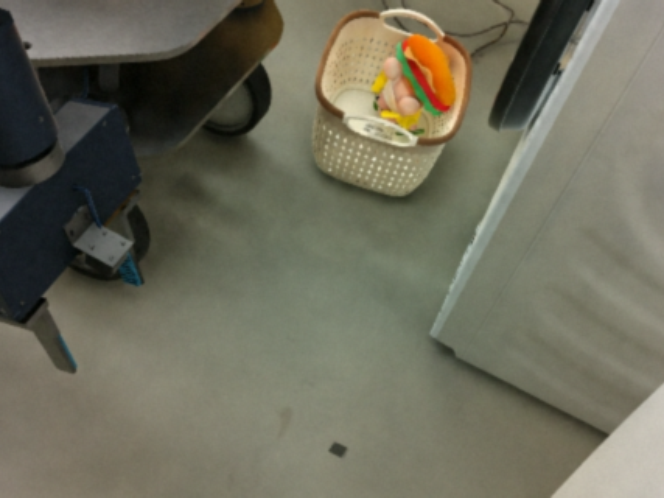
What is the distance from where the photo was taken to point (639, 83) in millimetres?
766

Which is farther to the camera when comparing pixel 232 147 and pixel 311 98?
pixel 311 98

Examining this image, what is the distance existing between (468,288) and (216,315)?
1.115ft

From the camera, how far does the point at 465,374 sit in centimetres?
114.7

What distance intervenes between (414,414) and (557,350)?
8.01 inches

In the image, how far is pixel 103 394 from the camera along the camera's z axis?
101.6 cm

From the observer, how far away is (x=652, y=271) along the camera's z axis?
0.904 m

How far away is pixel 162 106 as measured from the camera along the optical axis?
3.235ft

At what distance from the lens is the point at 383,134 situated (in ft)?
4.632

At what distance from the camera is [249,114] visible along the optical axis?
127.2 cm

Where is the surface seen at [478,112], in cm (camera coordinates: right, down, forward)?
(27.0, -25.2, 152.4)

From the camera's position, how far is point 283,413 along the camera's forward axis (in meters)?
1.051

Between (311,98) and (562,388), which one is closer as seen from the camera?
(562,388)

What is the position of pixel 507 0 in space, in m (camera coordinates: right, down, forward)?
(0.383, -0.541, 1.795)

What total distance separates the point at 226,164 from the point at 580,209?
608mm

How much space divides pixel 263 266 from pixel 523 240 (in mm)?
400

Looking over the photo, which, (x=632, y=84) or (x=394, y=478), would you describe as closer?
(x=632, y=84)
